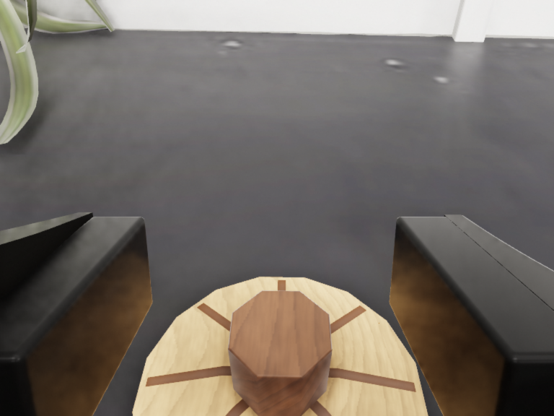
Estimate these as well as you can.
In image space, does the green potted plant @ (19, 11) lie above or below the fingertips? In the picture, the green potted plant @ (19, 11) is above the fingertips.
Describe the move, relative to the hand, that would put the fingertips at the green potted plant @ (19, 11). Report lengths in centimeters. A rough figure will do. Left: 21 centimeters / up: 8 centimeters / forward: 31 centimeters.
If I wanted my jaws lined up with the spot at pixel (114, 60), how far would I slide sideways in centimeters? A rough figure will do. Left: 12 centimeters.
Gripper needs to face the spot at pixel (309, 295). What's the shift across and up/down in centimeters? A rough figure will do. Right: 1 centimeter / down: 3 centimeters.
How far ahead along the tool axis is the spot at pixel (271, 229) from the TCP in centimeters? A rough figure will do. 10 centimeters.
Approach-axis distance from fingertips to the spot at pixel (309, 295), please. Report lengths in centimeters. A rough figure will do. 3 centimeters.
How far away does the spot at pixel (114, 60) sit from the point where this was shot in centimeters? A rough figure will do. 34 centimeters.
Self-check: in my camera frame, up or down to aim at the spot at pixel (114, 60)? Up.
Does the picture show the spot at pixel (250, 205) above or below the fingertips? The spot at pixel (250, 205) appears above the fingertips in the picture.
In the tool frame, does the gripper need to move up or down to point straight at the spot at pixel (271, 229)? Go down.
